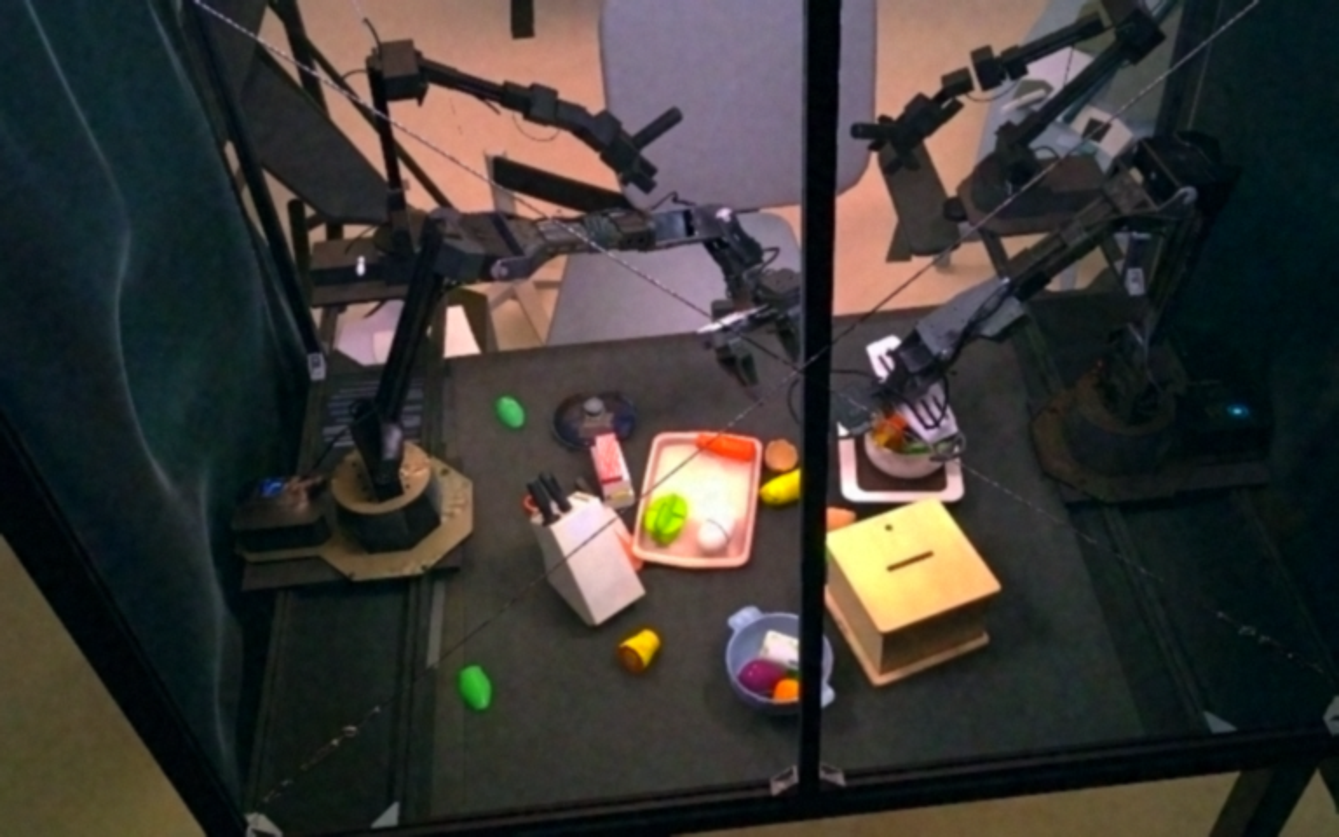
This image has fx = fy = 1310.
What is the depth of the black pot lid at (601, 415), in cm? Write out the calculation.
True size: about 12.1 cm
Opposite edges: (552, 429), (636, 406)
Size in pixels = sqrt((636 - 552)^2 + (429 - 406)^2) = 87 px
Depth = focal length * true size / size in pixels = 1310 * 12.1 / 87 = 182.2 cm
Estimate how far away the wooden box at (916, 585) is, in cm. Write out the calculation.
True size: about 19.4 cm
Opposite edges: (833, 618), (983, 559)
Size in pixels = sqrt((983 - 833)^2 + (618 - 559)^2) = 161 px
Depth = focal length * true size / size in pixels = 1310 * 19.4 / 161 = 157.9 cm
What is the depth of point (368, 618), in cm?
161.4
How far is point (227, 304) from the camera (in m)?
1.605
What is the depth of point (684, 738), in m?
1.470
